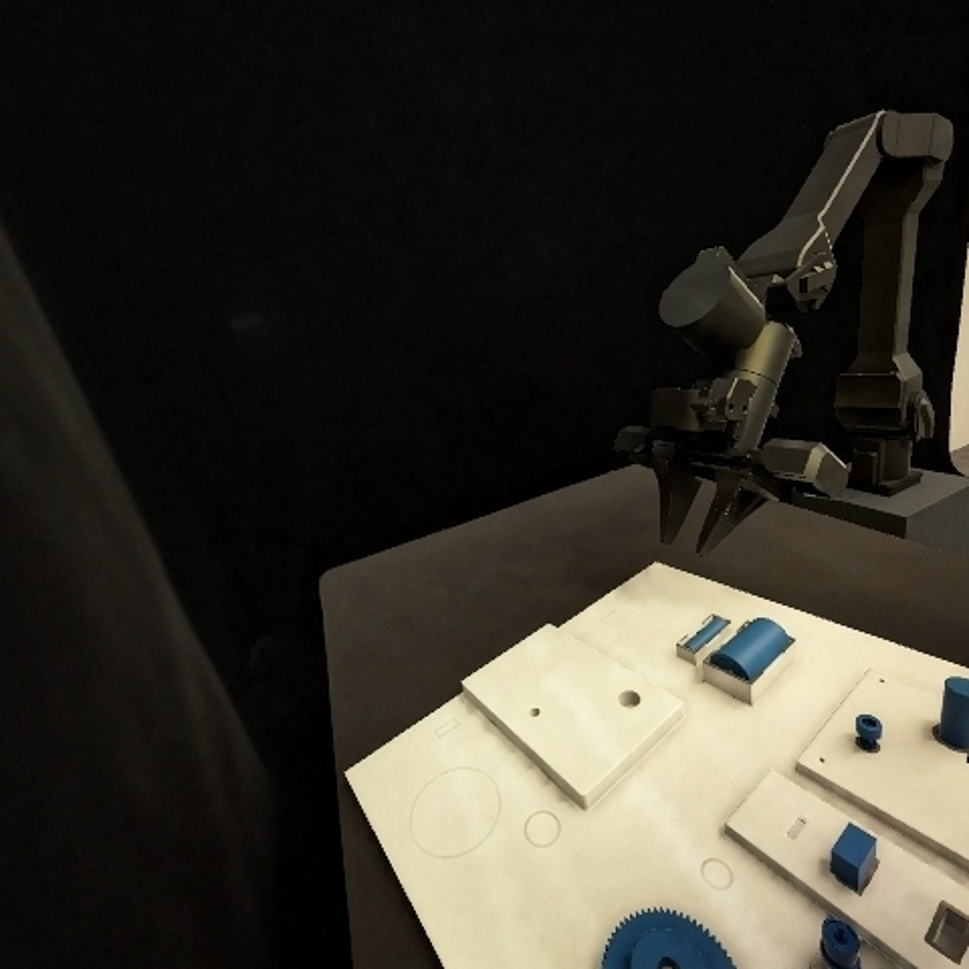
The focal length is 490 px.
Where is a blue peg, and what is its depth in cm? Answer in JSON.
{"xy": [965, 701], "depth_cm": 28.2}
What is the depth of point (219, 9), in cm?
101.2
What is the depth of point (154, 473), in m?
1.127
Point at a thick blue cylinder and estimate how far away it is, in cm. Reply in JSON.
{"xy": [754, 644], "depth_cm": 37.6}
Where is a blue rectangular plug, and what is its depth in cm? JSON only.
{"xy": [848, 852], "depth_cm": 24.2}
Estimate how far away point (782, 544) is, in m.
0.561
